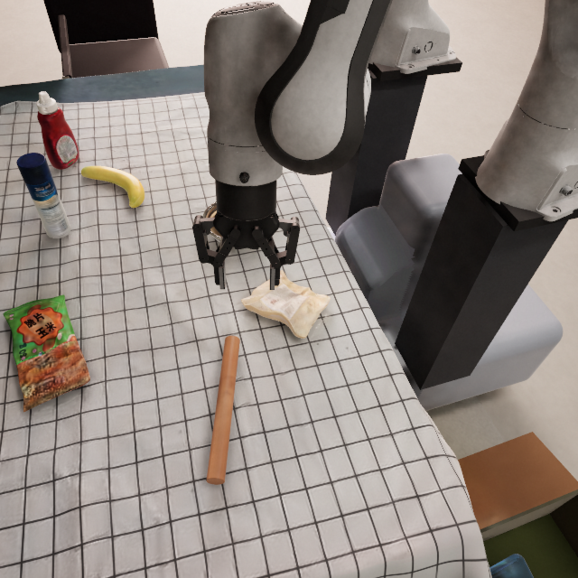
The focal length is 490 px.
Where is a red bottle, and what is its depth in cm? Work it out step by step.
Location: (60, 142)
Edges: (50, 114), (68, 167)
Size in pixels = √((68 − 50)² + (167 − 114)²) = 56 px
Real size ≈ 12.6 cm
Depth = focal length × real size / size in pixels = 490 × 12.6 / 56 = 110.2 cm
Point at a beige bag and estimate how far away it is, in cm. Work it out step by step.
Location: (297, 302)
Edges: (258, 286), (316, 319)
Size in pixels = √((316 − 258)² + (319 − 286)²) = 67 px
Real size ≈ 12.7 cm
Depth = focal length × real size / size in pixels = 490 × 12.7 / 67 = 92.9 cm
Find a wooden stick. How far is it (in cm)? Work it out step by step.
Location: (221, 406)
Edges: (215, 484), (233, 336)
Size in pixels = √((233 − 215)² + (484 − 336)²) = 149 px
Real size ≈ 23.9 cm
Depth = focal length × real size / size in pixels = 490 × 23.9 / 149 = 78.6 cm
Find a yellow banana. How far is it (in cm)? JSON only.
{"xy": [93, 172], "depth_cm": 110.3}
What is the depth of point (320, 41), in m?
0.399
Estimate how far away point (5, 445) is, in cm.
71.9
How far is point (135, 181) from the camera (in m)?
1.079
